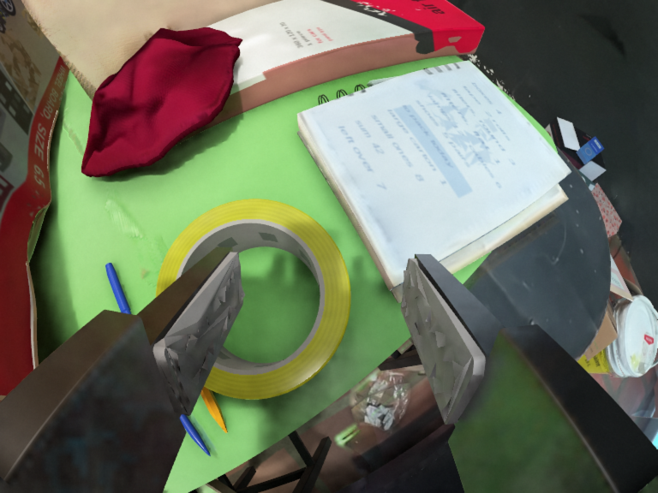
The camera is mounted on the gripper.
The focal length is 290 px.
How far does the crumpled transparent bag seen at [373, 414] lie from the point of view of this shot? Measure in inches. 30.6
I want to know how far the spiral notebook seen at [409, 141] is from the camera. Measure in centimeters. 20.1
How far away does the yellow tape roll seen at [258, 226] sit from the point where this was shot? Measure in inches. 6.3
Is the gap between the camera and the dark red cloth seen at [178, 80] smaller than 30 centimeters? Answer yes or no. yes
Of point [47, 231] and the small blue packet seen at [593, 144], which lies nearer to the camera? point [47, 231]
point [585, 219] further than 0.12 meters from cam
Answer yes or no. yes
